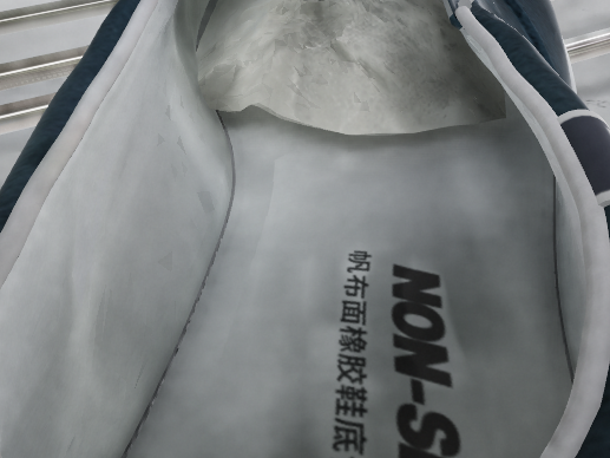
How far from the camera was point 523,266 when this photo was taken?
126 millimetres

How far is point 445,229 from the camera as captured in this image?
0.441 ft

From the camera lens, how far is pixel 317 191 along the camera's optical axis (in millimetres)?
145

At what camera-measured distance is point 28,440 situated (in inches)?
3.09

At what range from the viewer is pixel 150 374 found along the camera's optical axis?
10.8 cm

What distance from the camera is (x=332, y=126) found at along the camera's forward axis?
0.146 meters

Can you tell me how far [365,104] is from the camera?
5.68 inches

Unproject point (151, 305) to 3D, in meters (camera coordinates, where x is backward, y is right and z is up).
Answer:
(-0.109, -0.021, -0.010)

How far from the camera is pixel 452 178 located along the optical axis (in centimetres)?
14.4

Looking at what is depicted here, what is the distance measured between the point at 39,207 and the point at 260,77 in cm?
8.4

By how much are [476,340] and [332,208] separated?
39 millimetres

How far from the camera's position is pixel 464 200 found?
0.140 metres

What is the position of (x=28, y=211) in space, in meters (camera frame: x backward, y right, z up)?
(-0.069, -0.024, 0.002)

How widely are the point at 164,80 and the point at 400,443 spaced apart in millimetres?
67

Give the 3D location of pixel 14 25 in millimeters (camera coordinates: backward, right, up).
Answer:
(-383, -143, 101)
